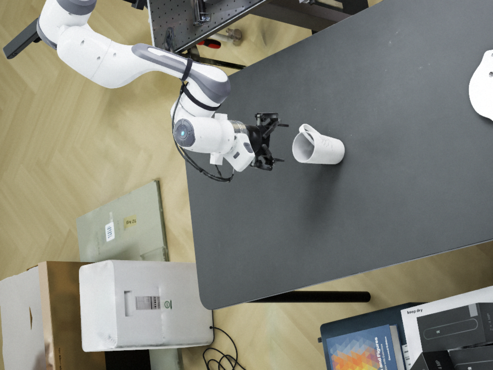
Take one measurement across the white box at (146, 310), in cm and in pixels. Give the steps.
True size: about 34.6 cm
Edges: (144, 261), (148, 349)
Size in the image = sqrt((148 - 144)^2 + (349 - 261)^2) = 88 px
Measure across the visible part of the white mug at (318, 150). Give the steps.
True size: about 14.4 cm
Edges: (294, 138), (340, 161)
Size in the image = sqrt((340 - 294)^2 + (161 - 138)^2) = 51 px
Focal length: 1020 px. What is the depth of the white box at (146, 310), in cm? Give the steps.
Distance = focal length * true size / size in the image = 1020 * 34.6 / 88 = 401.0 cm
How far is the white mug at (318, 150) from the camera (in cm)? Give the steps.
Distance = focal length * true size / size in the image = 1020 * 14.4 / 51 = 288.0 cm
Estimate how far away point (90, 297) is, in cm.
404.3
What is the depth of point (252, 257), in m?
3.025
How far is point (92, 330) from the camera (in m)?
4.017
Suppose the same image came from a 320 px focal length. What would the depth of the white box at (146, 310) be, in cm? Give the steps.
Distance = focal length * true size / size in the image = 320 * 34.6 / 88 = 125.8 cm
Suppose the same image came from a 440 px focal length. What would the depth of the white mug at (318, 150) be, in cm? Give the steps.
Distance = focal length * true size / size in the image = 440 * 14.4 / 51 = 124.2 cm
